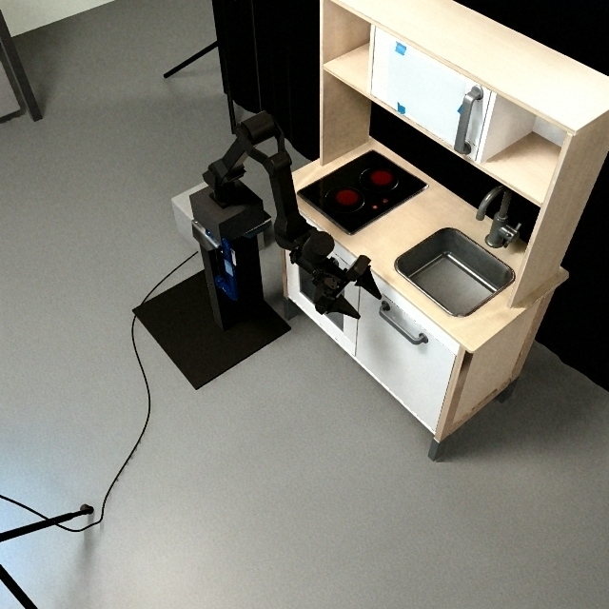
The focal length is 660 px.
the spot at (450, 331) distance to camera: 1.45 meters.
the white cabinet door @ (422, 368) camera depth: 1.64 meters.
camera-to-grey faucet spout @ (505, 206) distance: 1.52 meters.
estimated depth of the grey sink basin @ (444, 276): 1.65 meters.
